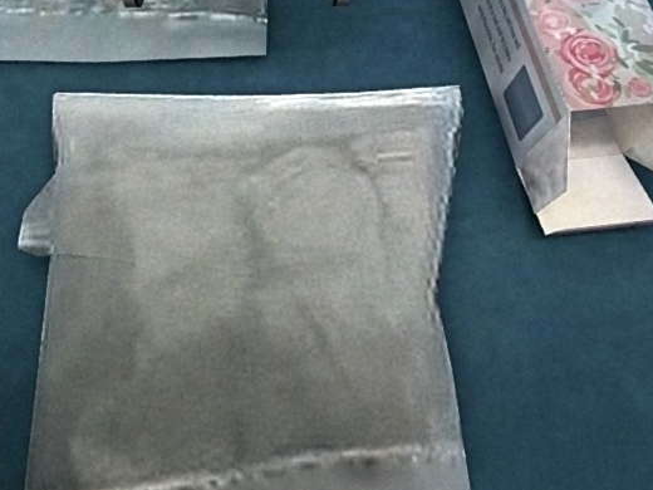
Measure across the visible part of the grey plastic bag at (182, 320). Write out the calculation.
Real size ≈ 17.4 cm
Endpoints: (42, 323), (440, 316)
Size in pixels = √((440 − 42)² + (323 − 316)²) = 398 px
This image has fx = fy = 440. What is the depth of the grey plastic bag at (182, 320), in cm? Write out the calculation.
Distance = focal length × real size / size in pixels = 440 × 17.4 / 398 = 19.2 cm
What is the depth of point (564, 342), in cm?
19.9
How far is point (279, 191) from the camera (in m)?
0.199
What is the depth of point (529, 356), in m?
0.197
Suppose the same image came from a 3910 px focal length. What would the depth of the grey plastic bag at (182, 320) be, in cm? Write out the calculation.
Distance = focal length × real size / size in pixels = 3910 × 17.4 / 398 = 170.9 cm
